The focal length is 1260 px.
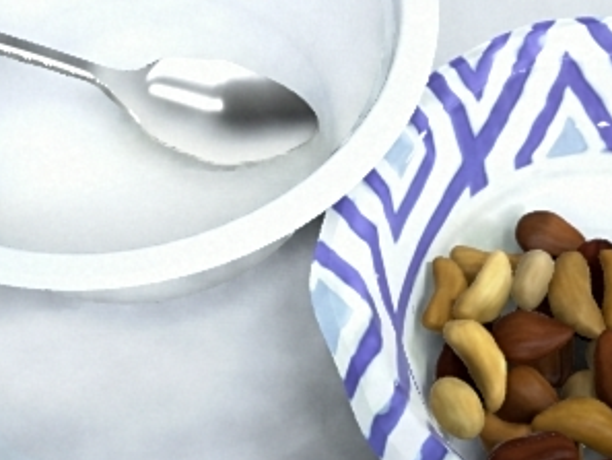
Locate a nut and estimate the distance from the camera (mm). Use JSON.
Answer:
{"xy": [450, 397], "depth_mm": 289}

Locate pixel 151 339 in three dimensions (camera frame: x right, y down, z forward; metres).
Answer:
(-0.039, 0.028, 0.320)

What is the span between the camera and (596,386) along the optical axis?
0.957 feet

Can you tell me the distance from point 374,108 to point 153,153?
86mm

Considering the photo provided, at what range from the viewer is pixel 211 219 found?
0.338 meters

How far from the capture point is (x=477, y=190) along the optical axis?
329 millimetres

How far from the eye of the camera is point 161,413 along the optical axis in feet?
1.011

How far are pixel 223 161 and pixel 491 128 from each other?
71 mm

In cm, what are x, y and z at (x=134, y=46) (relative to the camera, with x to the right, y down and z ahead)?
(-4.9, -5.3, 37.3)

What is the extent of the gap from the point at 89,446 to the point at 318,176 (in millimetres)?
89

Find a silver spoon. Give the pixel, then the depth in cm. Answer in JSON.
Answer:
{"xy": [252, 112], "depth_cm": 35.3}

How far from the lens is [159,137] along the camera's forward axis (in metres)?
0.336

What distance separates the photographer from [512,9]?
0.377m

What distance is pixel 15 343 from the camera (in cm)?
32.1

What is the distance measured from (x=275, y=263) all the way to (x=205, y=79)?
5.8 cm

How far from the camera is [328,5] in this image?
34.5 centimetres
